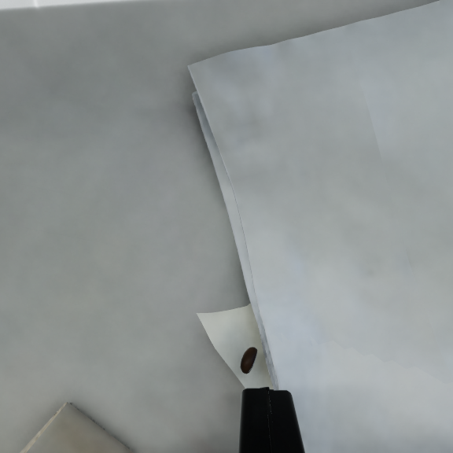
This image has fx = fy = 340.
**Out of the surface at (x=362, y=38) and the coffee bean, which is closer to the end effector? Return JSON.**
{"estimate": "coffee bean"}

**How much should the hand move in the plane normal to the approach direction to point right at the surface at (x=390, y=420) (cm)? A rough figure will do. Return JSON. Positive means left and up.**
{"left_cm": -5, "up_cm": -2}

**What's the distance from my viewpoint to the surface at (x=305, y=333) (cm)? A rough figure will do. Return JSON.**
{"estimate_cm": 13}

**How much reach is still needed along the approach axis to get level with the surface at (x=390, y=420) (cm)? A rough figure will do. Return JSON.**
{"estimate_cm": 3}

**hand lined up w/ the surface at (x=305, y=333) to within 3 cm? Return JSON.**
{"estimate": true}

